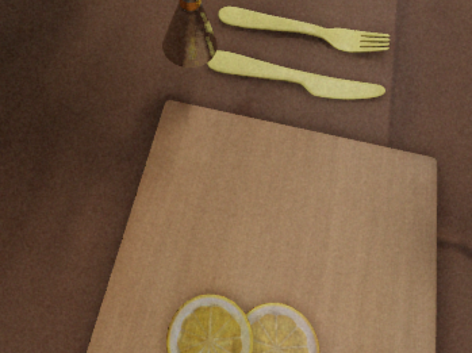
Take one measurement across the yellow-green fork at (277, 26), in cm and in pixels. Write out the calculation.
Physical span ≈ 16.3 cm
Endpoints: (219, 16), (383, 45)
Span in the image = √((383 − 219)² + (45 − 16)²) = 167 px
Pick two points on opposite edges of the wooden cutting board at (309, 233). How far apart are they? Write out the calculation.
Physical span ≈ 24.5 cm
Endpoints: (124, 233), (436, 233)
Span in the image = 436 − 124 = 312 px
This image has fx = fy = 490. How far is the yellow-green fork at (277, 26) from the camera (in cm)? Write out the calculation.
Depth = focal length × physical span ÷ span in the image = 490 × 16.3 ÷ 167 = 47.8 cm
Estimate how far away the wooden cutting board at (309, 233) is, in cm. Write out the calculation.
Depth = focal length × physical span ÷ span in the image = 490 × 24.5 ÷ 312 = 38.5 cm
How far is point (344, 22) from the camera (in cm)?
50.4
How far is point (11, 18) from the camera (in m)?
0.494
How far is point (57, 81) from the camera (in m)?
0.460
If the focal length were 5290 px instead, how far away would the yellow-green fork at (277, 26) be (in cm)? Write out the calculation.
Depth = focal length × physical span ÷ span in the image = 5290 × 16.3 ÷ 167 = 516.3 cm
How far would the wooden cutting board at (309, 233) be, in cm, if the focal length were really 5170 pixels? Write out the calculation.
Depth = focal length × physical span ÷ span in the image = 5170 × 24.5 ÷ 312 = 406.0 cm
